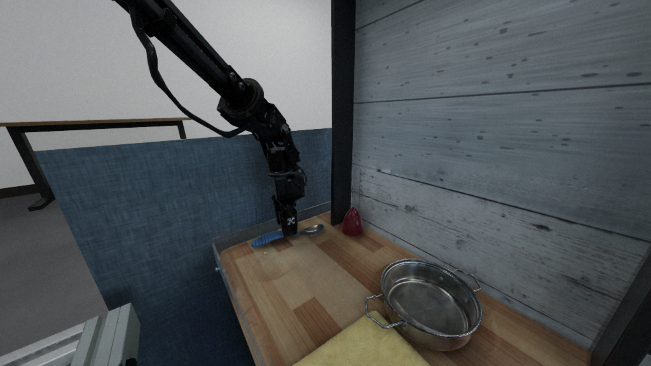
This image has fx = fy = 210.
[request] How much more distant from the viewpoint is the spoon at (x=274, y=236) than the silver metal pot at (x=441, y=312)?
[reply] 12.4 cm.
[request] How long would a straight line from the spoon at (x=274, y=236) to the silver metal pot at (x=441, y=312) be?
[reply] 25.4 cm.
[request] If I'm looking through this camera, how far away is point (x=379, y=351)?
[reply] 18.6 cm.
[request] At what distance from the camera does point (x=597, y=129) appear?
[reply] 16.0 cm.
